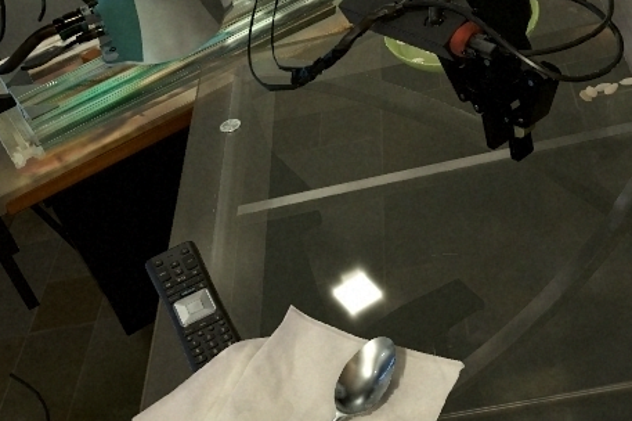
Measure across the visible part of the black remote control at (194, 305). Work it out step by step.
Physical span ~ 4.6 cm
Opposite edges: (170, 317), (218, 294)
Apparent span = sqrt((218 - 170)**2 + (317 - 294)**2) = 53 px
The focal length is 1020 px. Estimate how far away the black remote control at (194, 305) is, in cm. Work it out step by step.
Distance from the camera = focal length * physical span / apparent span = 1020 * 4.6 / 53 = 88.5 cm
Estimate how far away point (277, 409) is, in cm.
80.7
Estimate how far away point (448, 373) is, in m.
0.805
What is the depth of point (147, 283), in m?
1.891
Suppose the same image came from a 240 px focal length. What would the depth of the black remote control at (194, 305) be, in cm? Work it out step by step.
Distance from the camera = focal length * physical span / apparent span = 240 * 4.6 / 53 = 20.8 cm
